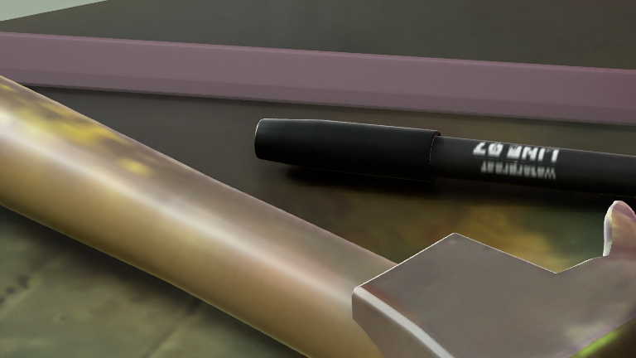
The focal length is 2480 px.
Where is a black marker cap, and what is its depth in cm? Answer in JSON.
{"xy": [368, 149], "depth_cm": 62.5}
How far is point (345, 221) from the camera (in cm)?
61.2
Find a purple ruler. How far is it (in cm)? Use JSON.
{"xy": [189, 74], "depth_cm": 69.3}
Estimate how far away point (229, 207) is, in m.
0.55
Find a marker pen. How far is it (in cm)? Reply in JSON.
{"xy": [562, 167], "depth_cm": 61.1}
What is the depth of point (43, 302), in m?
0.58
